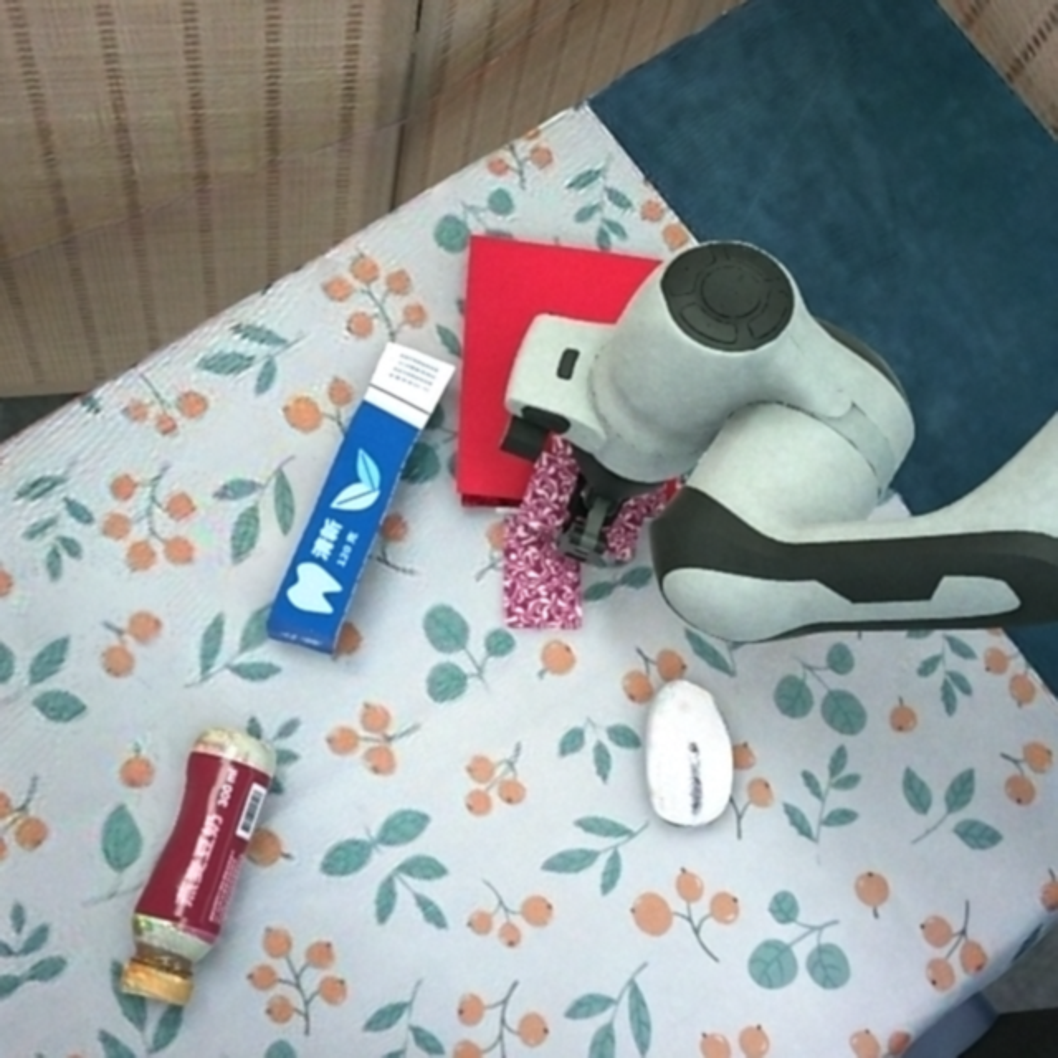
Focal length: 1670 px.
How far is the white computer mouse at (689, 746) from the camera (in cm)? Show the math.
True size ~ 10.2 cm
Edges: (689, 683), (689, 828)
Apparent size = 828 - 683 = 145 px
Depth = focal length * true size / apparent size = 1670 * 10.2 / 145 = 117.5 cm
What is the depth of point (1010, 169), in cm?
140.1
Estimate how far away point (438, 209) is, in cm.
130.5
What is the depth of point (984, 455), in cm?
131.2
